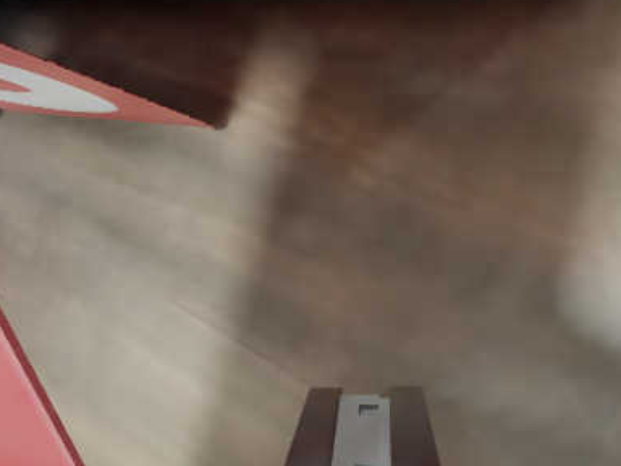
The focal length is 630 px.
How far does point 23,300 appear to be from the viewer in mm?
199

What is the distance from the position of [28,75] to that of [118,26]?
6.2 cm

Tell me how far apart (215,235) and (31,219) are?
6.9 cm

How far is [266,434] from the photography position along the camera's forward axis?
0.154 m

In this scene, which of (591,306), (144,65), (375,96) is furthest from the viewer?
(144,65)

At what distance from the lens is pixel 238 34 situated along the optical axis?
176 mm

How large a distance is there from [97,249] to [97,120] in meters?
0.040

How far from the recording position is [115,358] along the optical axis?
179 mm

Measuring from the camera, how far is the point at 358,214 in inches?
5.94

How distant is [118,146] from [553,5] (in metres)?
0.126

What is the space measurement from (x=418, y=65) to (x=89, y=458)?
13.6cm

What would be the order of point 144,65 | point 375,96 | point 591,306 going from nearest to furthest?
point 591,306 < point 375,96 < point 144,65

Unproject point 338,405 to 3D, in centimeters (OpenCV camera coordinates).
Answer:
(0.3, 1.8, 6.4)

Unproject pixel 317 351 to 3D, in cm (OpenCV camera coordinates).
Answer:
(0.2, 2.8, 15.1)

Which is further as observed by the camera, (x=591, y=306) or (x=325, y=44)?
(x=325, y=44)

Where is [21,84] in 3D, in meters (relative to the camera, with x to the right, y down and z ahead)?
(-0.068, -0.035, 0.157)

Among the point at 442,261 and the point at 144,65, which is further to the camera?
the point at 144,65

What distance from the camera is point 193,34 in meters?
0.184

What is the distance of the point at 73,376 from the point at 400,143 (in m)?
0.113

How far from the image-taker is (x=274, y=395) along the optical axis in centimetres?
15.5

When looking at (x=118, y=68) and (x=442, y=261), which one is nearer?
(x=442, y=261)

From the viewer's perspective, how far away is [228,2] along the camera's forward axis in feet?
0.589

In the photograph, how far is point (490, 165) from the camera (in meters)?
0.137
